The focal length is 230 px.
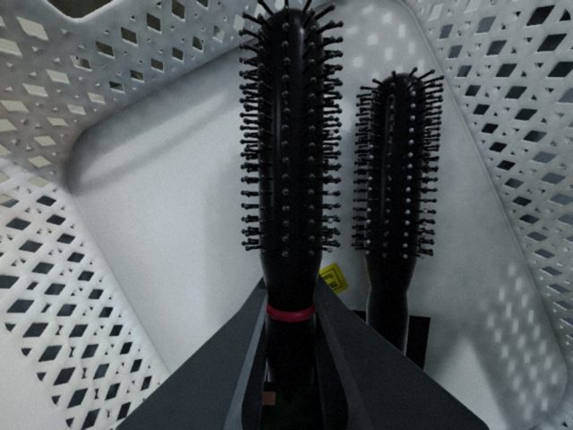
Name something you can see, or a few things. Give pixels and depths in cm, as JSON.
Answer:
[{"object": "black brush", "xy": [300, 143], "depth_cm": 8.1}]

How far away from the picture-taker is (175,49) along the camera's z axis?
0.492m

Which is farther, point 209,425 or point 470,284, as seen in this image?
point 470,284

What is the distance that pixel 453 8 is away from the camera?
11.6 cm

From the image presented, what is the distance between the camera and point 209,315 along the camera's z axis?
14.6 cm

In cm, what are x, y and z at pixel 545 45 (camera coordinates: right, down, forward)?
(16.1, -10.6, 14.1)

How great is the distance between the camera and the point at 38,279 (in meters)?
0.108

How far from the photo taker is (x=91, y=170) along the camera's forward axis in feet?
0.452

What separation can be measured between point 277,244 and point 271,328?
0.116 feet

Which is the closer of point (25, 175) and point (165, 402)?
point (165, 402)

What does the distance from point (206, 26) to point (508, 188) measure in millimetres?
192

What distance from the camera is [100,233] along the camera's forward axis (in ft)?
0.460

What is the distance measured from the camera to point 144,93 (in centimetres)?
13.2

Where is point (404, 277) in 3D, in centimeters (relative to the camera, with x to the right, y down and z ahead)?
(5.9, 3.1, 11.4)

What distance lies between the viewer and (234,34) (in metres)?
0.125

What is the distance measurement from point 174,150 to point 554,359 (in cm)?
28.5

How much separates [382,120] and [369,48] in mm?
59

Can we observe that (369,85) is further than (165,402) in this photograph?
Yes
